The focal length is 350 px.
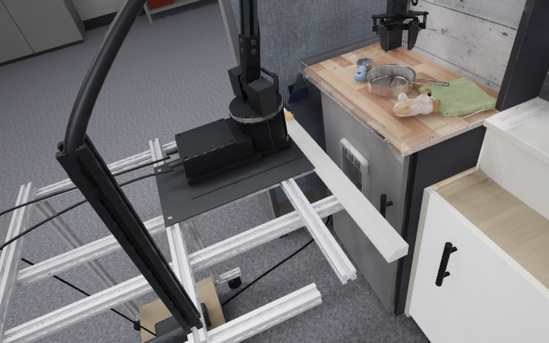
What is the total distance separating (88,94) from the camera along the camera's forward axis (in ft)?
0.77

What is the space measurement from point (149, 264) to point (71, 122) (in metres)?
0.15

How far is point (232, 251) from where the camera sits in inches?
20.68

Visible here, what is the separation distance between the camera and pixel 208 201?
0.56 metres

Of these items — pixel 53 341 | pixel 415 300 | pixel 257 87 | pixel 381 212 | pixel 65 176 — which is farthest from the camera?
pixel 65 176

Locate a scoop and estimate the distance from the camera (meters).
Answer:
[362,63], 0.802 meters

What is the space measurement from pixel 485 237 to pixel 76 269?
1.31 meters

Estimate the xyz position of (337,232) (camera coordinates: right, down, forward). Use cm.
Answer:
(20.7, 20.0, 114.7)

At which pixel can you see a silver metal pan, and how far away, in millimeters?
(385, 76), 753 millimeters

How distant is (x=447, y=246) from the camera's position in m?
0.61

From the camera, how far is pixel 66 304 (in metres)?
1.17

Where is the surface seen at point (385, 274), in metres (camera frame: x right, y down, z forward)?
(0.275, 0.255, 0.865)

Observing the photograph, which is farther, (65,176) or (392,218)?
(65,176)

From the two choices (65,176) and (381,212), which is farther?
(65,176)

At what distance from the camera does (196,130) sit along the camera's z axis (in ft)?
2.04

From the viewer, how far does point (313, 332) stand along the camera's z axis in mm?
970

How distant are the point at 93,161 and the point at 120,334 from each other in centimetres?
101.8

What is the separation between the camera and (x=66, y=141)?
0.23 metres

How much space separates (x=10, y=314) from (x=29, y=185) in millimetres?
791
